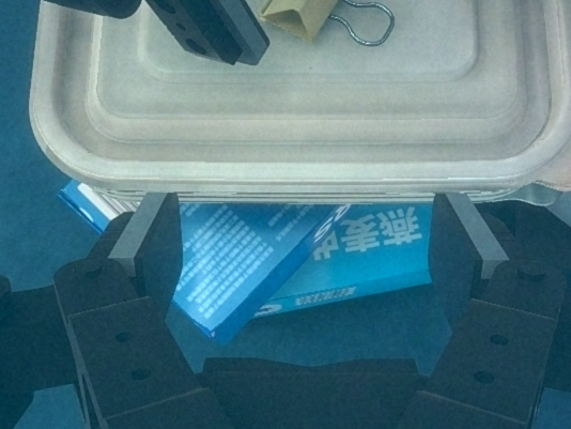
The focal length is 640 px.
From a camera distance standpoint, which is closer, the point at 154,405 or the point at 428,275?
the point at 154,405

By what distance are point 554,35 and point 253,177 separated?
10.9 cm

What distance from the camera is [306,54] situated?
0.203 meters

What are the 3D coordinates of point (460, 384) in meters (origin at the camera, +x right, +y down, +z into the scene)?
(0.021, 0.021, 0.078)

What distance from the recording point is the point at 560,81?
20.3 cm

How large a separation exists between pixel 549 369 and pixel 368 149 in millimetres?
106

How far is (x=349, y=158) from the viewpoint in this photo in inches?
7.99

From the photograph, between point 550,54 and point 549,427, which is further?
point 549,427

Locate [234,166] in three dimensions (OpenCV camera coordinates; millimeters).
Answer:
(-15, -15, 195)

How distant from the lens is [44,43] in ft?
0.680

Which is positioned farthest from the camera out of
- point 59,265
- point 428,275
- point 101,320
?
point 59,265

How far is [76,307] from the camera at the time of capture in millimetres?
104

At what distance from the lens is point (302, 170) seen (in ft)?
0.637

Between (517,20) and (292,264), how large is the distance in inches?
5.33

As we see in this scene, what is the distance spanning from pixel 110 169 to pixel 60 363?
92 mm

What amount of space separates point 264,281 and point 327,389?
6.81 inches

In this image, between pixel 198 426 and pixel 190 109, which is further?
pixel 190 109

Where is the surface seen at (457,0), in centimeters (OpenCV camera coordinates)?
(5.5, -6.9, 20.8)

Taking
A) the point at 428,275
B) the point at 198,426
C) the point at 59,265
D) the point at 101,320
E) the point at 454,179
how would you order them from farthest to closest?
the point at 59,265
the point at 428,275
the point at 454,179
the point at 101,320
the point at 198,426

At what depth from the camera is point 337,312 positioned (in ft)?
1.159

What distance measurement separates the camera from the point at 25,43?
40.2cm

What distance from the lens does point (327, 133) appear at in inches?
7.98

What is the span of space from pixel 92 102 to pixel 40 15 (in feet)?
0.123
